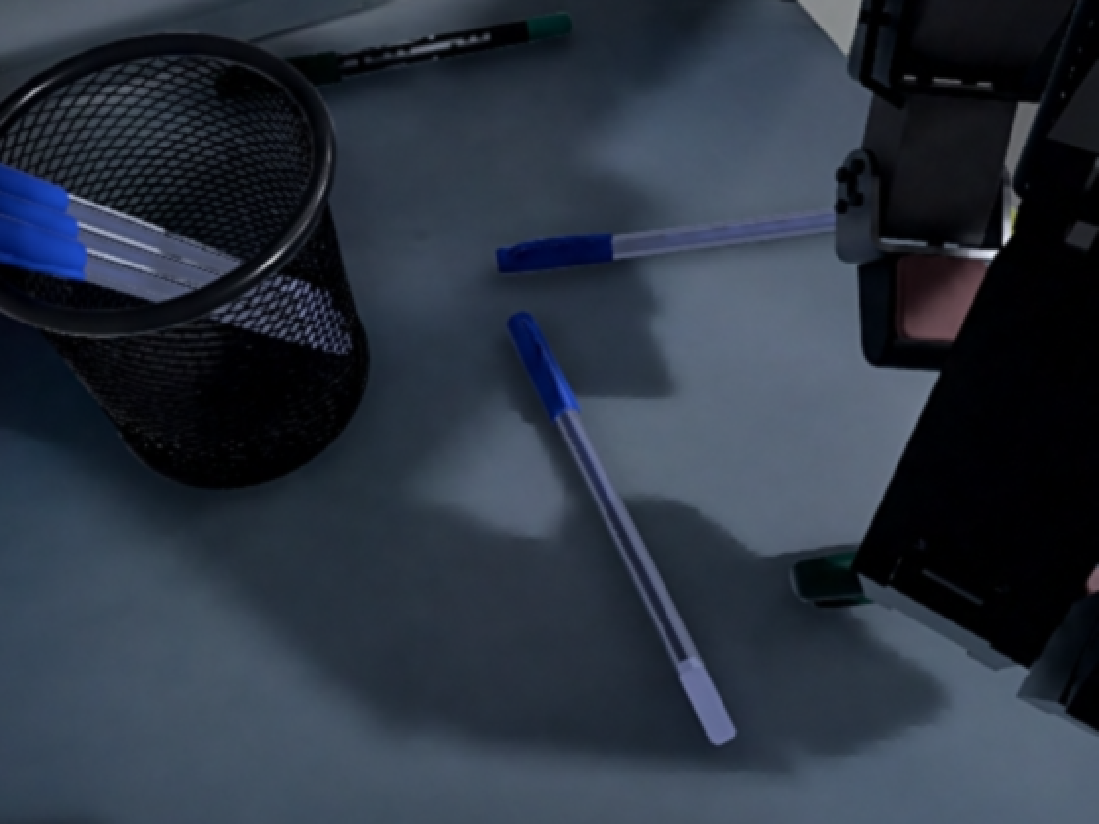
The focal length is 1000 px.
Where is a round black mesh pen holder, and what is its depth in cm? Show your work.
Position in the image: (179, 427)
Opposite edges: (34, 74), (356, 408)
Size in pixels = √((356 - 34)² + (408 - 74)²) = 464 px
Actual size ≈ 12.8 cm
Depth = focal length · actual size / size in pixels = 1000 · 12.8 / 464 = 27.6 cm
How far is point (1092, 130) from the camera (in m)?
0.117
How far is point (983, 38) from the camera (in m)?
0.230
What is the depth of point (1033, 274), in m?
0.127
